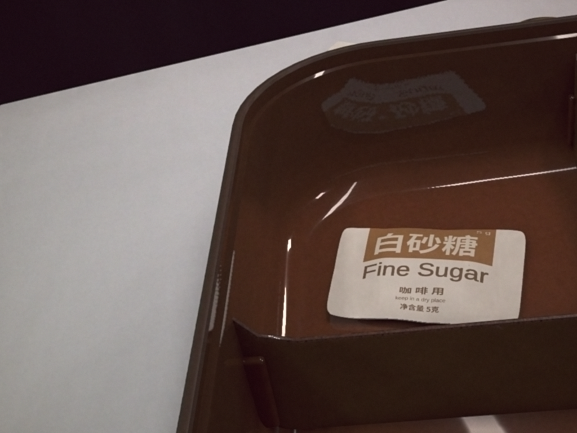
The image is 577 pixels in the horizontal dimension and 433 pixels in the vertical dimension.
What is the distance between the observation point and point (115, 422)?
0.288 m

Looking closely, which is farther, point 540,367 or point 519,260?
point 519,260

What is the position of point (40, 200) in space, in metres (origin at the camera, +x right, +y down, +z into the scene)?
(-0.115, -0.007, 0.408)

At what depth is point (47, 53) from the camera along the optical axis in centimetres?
142.6

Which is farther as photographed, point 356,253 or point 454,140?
point 454,140

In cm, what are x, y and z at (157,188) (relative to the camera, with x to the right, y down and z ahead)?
(-5.9, -1.3, 40.0)

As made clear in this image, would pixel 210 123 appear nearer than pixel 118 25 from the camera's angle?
Yes

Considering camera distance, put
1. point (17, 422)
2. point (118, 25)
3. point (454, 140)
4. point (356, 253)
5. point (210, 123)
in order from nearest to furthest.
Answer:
point (17, 422), point (356, 253), point (454, 140), point (210, 123), point (118, 25)

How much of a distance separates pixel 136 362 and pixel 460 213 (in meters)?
0.135

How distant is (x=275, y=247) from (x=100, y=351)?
7.4 centimetres

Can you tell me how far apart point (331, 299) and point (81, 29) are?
119.7cm

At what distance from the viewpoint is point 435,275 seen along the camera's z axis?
0.999 ft

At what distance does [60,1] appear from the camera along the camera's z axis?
1.368 metres

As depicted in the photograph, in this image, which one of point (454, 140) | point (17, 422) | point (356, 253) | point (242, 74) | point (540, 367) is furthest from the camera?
point (242, 74)

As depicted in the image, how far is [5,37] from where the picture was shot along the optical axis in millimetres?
1424

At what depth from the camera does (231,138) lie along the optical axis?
0.295m

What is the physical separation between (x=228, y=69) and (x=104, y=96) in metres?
0.070

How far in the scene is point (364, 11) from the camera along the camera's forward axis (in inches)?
57.73

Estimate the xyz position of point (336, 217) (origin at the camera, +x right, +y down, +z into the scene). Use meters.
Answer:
(0.019, 0.000, 0.353)

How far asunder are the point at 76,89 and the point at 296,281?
0.769 ft

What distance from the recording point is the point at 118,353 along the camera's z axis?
31.5cm

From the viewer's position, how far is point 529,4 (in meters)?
0.495

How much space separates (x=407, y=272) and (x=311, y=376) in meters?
0.071
